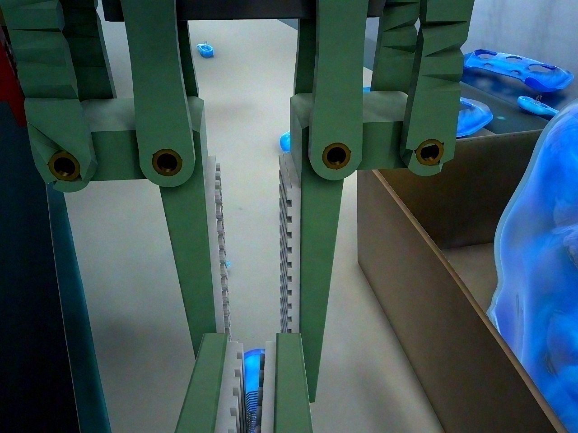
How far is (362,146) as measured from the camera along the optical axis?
0.11m

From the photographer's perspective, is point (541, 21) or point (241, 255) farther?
point (541, 21)

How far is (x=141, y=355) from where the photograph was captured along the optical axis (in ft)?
0.90

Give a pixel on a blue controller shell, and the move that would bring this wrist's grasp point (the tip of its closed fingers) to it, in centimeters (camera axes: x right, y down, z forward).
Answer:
(467, 124), offset (17.8, -12.2, 40.0)

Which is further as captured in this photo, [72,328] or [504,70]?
[504,70]

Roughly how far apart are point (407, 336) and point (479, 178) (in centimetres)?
11.8

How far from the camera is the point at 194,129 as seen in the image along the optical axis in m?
0.11

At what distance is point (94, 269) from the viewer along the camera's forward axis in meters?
0.34

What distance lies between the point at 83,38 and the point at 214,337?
74mm

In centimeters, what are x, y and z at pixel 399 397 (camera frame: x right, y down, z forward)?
(5.3, 8.7, 25.3)

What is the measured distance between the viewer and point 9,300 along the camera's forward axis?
140.6cm

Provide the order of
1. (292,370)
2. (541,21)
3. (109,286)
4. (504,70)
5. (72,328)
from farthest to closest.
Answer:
1. (541,21)
2. (504,70)
3. (109,286)
4. (72,328)
5. (292,370)

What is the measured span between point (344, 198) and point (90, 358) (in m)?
0.22

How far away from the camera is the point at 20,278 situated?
1481mm

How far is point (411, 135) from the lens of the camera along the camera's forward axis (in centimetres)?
10.9

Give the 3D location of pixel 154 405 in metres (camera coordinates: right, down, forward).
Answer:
(-0.063, 0.090, 0.250)

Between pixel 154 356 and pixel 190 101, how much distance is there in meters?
0.19

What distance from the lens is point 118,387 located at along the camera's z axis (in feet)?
0.85
